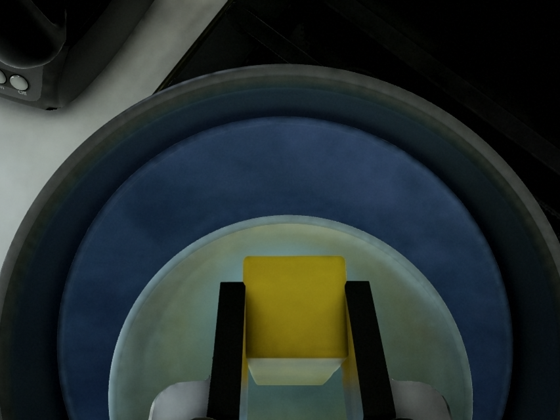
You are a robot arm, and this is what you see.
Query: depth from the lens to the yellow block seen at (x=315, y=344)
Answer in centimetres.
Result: 12.6 centimetres.
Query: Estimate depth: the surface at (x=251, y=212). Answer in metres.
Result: 0.256 metres.
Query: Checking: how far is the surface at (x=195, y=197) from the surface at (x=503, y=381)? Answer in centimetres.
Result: 14.8 centimetres.
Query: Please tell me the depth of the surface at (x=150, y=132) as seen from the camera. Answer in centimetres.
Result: 18.1 centimetres.
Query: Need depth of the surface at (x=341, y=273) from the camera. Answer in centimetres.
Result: 13.3 centimetres.
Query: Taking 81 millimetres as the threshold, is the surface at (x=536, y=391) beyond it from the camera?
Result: Yes.
